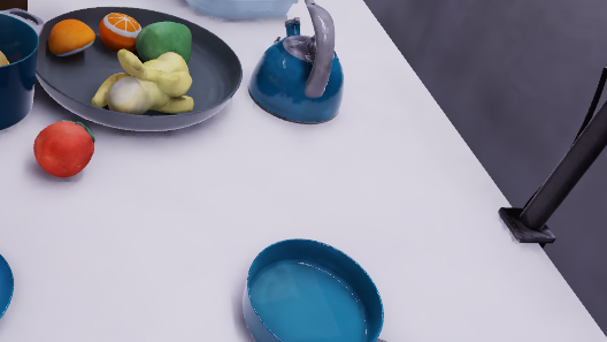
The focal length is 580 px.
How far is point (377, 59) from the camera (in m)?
0.915
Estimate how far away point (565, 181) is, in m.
0.585
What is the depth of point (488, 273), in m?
0.566
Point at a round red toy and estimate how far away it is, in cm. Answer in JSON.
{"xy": [66, 151], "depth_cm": 52.2}
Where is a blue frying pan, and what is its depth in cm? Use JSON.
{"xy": [330, 309], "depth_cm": 48.5}
